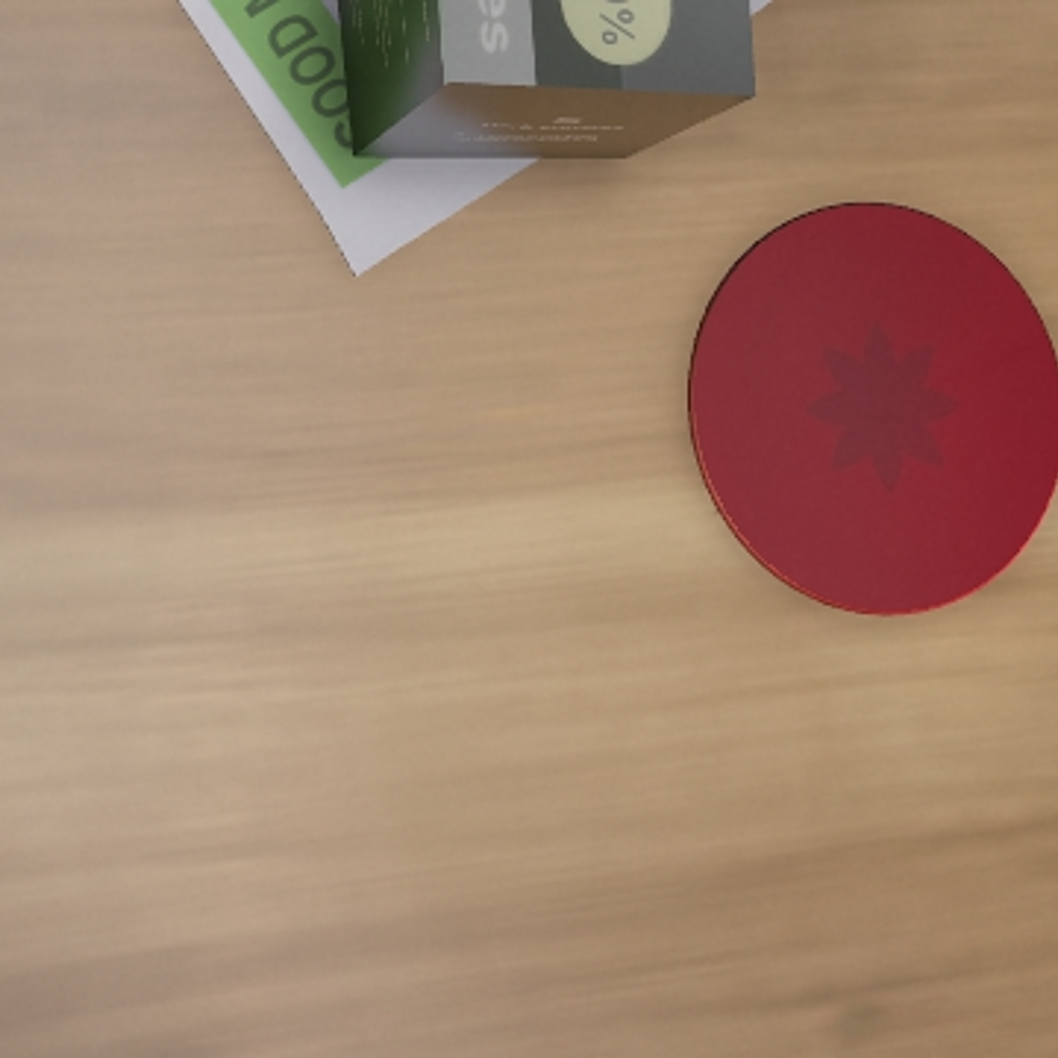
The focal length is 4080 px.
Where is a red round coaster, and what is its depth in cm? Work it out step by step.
Position in the image: (818, 427)
Edges: (877, 203), (877, 614)
Span in the image = 614 - 203 = 411 px
Physical span ≈ 9.0 cm
Distance from the camera = focal length × physical span / span in the image = 4080 × 9.0 / 411 = 89.3 cm
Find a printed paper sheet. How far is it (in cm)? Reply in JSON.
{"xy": [265, 51], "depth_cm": 83.7}
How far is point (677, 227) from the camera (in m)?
0.875
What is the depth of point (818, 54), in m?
0.895
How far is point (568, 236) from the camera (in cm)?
86.4
